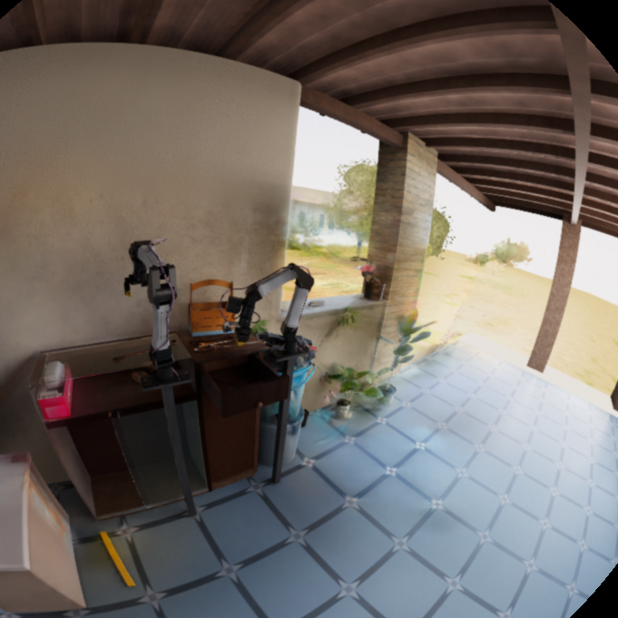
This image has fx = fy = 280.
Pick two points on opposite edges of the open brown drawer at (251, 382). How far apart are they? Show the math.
Physical size ≈ 38.0 cm
Edges: (207, 392), (288, 375)
Size in the image = √((288 - 207)² + (392 - 375)²) = 83 px
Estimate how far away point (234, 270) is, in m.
1.67
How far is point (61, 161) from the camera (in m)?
0.90
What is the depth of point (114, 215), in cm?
116.8
